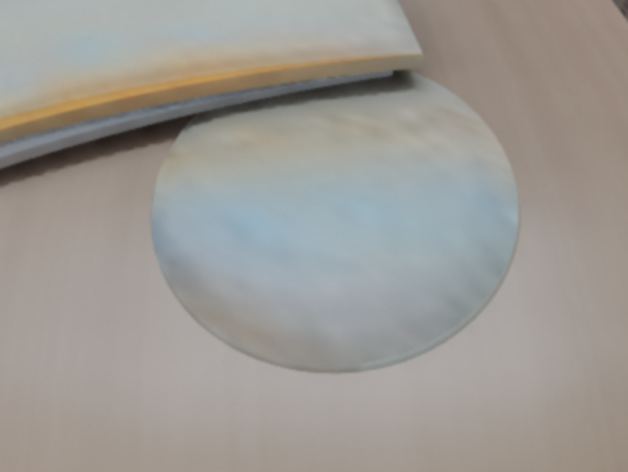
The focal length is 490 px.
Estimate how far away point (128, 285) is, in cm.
8.1
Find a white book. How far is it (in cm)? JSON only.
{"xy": [237, 32], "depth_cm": 9.9}
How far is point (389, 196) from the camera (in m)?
0.087
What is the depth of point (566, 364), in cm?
7.3
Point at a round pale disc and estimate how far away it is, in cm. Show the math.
Position in the image: (282, 215)
Edges: (160, 267), (519, 192)
Span in the image = √((519 - 160)² + (267 - 192)²) = 367 px
Actual span ≈ 6.7 cm
Depth = focal length × actual span / span in the image = 490 × 6.7 / 367 = 8.9 cm
